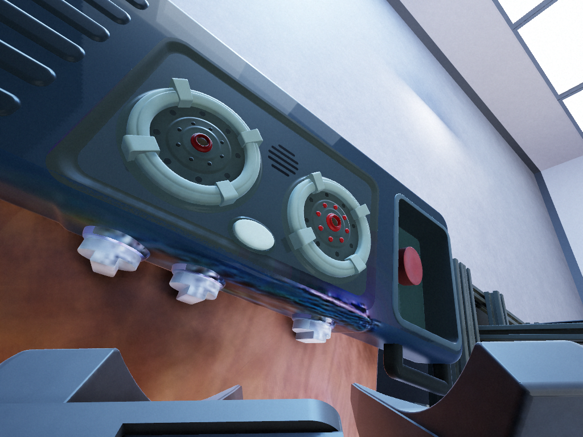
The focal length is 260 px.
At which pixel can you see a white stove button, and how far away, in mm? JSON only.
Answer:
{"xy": [254, 229], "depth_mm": 165}

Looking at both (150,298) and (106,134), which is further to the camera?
(150,298)

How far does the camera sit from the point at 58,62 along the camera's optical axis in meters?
0.136

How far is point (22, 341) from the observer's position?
12.4 cm

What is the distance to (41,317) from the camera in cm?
13.0

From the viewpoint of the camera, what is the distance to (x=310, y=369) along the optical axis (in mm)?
202

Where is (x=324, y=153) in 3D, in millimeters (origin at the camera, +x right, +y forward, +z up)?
(30, 240, 60)

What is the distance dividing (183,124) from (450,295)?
30.0 cm

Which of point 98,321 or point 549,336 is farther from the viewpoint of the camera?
point 549,336

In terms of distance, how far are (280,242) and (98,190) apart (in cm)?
10.5

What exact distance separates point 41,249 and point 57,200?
4.0cm

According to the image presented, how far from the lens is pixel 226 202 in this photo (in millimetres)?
159

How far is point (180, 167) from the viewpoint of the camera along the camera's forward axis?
6.07 inches

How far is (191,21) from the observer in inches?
7.90

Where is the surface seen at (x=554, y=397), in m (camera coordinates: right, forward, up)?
(0.039, 0.039, -0.027)

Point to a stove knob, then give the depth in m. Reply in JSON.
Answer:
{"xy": [307, 330], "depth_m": 0.185}

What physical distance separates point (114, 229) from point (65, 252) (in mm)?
40

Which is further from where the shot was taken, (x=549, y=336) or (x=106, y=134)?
(x=549, y=336)

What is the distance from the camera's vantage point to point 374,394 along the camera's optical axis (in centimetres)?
10.7
